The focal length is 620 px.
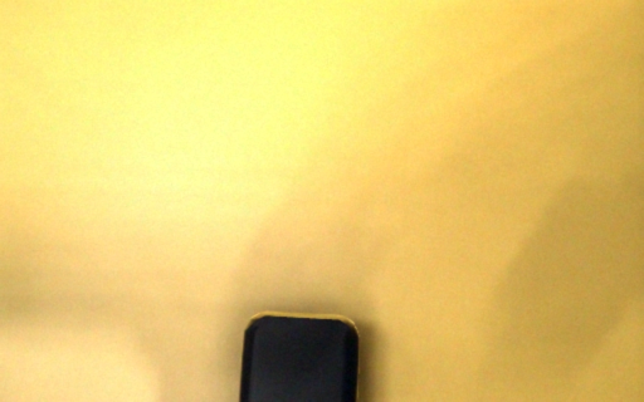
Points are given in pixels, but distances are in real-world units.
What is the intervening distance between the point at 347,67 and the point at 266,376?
5.5 cm

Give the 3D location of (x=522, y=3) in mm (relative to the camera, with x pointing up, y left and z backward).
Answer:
(35, -35, -109)

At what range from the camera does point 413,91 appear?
109 mm

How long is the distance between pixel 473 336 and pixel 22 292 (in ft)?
0.26

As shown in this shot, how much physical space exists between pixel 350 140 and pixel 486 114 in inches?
0.95

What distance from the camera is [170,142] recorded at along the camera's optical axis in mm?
109

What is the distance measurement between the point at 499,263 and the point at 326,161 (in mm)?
35

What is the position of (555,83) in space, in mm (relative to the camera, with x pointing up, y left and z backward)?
(21, -41, -109)

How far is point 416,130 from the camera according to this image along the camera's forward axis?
0.11 metres

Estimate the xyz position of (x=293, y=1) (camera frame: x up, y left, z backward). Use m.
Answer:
(0.035, 0.005, -0.109)

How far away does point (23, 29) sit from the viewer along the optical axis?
0.11 m

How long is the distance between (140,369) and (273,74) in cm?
5.7

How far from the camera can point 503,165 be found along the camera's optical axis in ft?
0.36

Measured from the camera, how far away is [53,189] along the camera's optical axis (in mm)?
109

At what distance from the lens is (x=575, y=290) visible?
108 millimetres

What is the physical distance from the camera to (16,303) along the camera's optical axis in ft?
0.36

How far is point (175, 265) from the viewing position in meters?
0.11

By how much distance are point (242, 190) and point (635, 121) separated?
0.07 metres
